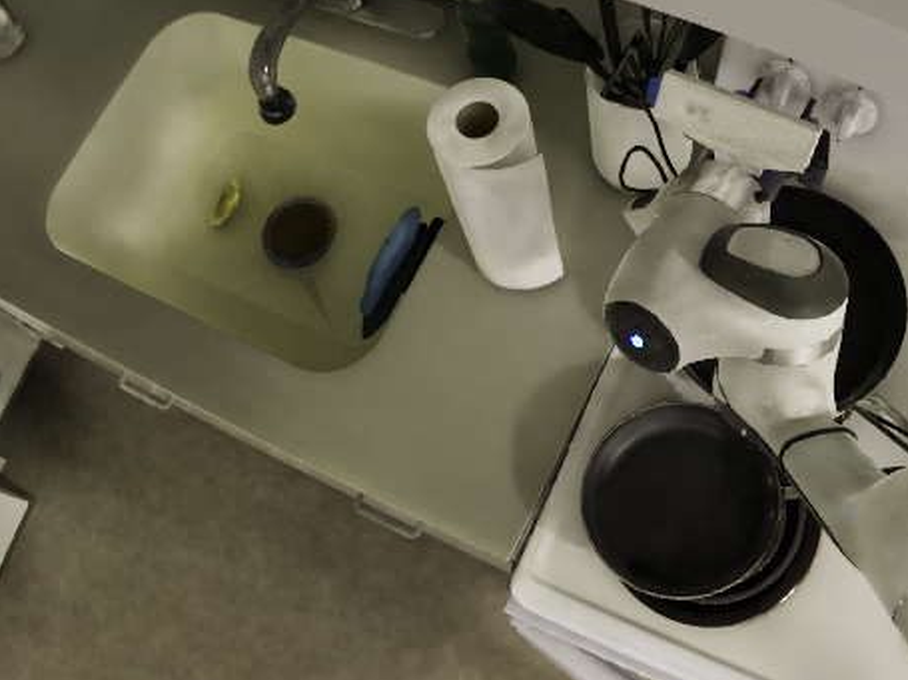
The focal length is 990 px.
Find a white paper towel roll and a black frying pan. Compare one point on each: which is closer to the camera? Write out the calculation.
White paper towel roll: pixel (471, 124), depth: about 88.8 cm
Black frying pan: pixel (691, 503), depth: about 103.1 cm
Depths: 88.8 < 103.1
Closer: white paper towel roll
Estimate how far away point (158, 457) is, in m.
2.034
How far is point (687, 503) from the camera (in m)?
1.032
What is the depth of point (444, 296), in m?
1.118
